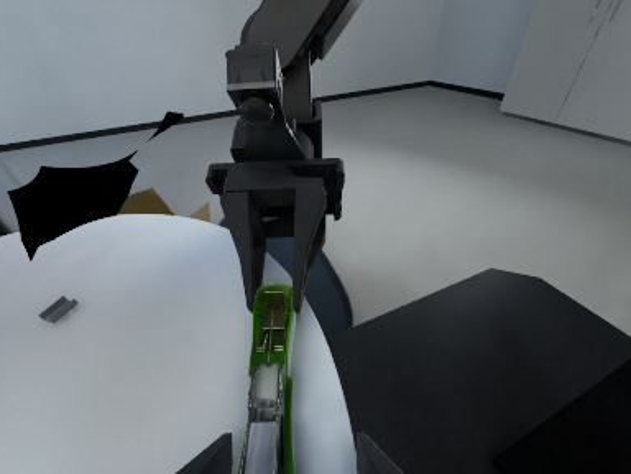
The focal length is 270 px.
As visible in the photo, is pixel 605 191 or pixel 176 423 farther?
pixel 605 191

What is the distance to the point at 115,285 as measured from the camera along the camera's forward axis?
22.2cm

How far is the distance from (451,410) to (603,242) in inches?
42.81

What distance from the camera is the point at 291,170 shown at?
19.5cm

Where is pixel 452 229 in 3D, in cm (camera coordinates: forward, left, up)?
(111.0, -55.5, 3.2)

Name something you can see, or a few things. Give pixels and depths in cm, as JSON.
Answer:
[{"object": "green stapler", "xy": [281, 321], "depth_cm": 17.1}, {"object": "silver staple strip", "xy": [64, 306], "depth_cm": 19.8}]

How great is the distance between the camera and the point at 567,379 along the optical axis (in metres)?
0.40

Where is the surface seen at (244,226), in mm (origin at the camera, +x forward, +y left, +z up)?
(174, 48, 7)

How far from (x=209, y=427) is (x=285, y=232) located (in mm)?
142

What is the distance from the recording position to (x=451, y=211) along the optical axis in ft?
3.98

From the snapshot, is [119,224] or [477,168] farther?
[477,168]

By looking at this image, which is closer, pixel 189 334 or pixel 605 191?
pixel 189 334

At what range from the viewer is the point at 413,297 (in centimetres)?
85.1

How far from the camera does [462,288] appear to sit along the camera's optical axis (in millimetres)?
541

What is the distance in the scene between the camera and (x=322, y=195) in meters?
0.18

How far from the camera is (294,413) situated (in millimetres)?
143

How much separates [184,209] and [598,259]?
1709mm

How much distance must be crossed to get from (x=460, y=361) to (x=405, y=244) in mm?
656
